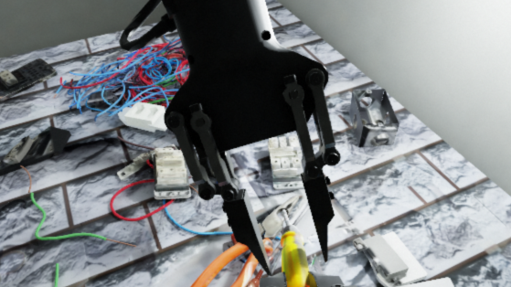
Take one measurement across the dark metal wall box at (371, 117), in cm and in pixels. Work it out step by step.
True span ≈ 7.1 cm
Opposite edges: (351, 119), (395, 115)
Span in the image = √((395 - 351)² + (119 - 115)²) = 44 px
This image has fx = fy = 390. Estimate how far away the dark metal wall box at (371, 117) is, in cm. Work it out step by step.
Distance = focal length × true span / span in the image = 390 × 7.1 / 44 = 62.9 cm
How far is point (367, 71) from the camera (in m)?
0.74
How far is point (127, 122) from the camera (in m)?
0.65
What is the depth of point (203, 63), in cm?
19.6
